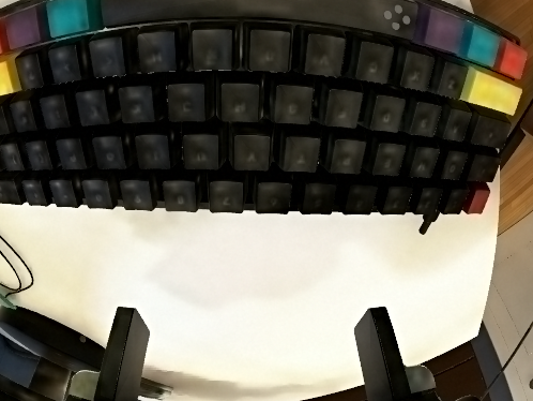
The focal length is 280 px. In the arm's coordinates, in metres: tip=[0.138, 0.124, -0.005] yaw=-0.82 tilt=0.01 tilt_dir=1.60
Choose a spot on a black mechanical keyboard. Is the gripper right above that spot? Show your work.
Black mechanical keyboard: at (249, 50)
Where the gripper would land: (249, 197)
Offset right in the image ≈ -0.002 m
Offset up in the image ≈ 0.085 m
Image right, in the arm's axes = (cos(yaw), sin(yaw)) = (cos(-0.82), sin(-0.82)) = (0.682, -0.731)
Image up, in the arm's axes = (-sin(yaw), cos(yaw)) = (0.731, 0.682)
Move = offset right × image right + offset up × image up = -0.002 × (0.682, -0.731) + 0.085 × (0.731, 0.682) = (0.061, 0.059) m
Goal = tip + move = (0.138, 0.124) + (0.061, 0.059) = (0.199, 0.183) m
Distance to move = √(0.061² + 0.059²) = 0.085 m
Lined up (within 0.02 m)? 0.085 ≥ 0.02, so no
